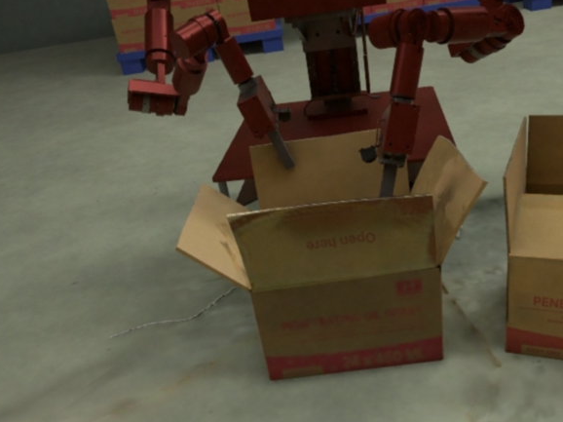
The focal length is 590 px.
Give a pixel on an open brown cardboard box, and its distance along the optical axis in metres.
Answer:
(350, 272), 0.992 metres

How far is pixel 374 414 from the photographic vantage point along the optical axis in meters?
0.987

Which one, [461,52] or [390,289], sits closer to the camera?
[390,289]

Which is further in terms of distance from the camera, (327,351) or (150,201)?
(150,201)

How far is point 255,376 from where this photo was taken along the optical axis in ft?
3.698

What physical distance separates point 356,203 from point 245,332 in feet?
1.584

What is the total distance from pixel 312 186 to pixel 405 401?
484 millimetres

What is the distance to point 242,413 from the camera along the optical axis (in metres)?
1.045

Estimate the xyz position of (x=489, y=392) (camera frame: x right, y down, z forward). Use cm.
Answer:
(36.1, 31.4, 98.6)

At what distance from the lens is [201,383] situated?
44.76 inches

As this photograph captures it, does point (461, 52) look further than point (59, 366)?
No

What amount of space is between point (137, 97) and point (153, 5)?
10.87 inches

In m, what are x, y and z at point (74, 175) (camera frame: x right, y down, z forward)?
(-0.798, -0.132, 2.346)

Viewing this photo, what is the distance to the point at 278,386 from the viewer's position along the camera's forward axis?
109.2 cm

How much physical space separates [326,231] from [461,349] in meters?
0.388

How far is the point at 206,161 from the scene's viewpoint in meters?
2.260

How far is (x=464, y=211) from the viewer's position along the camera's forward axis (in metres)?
0.967

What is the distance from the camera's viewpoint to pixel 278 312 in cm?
103.4
